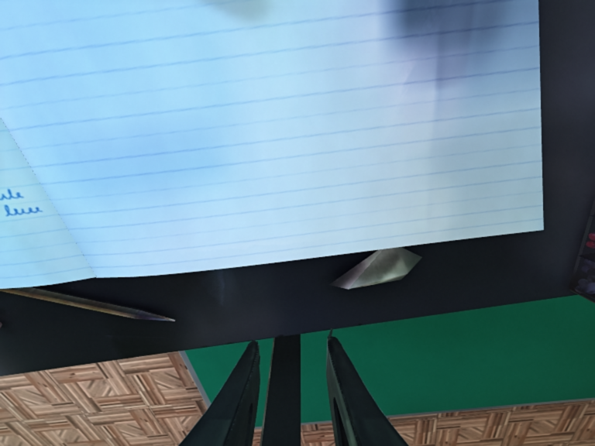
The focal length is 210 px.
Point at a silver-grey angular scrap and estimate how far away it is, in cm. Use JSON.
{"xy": [392, 267], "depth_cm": 14.0}
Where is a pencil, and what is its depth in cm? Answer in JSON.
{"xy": [117, 310], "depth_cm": 16.4}
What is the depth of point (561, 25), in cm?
10.4
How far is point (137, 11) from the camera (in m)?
0.073
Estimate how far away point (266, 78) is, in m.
0.081
